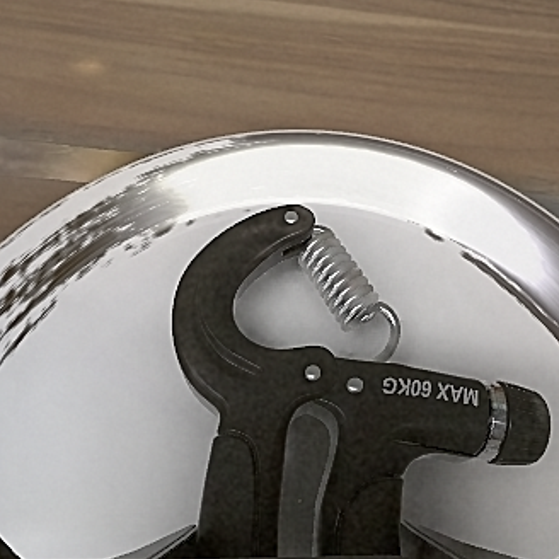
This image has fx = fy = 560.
**Sideways adjustment for the spot at [210, 391]? A rough figure will do. Spell it out.**
one inch left

**What distance is the spot at [210, 391] from the camera at? A rough figure will do. Spell it out.**
six inches

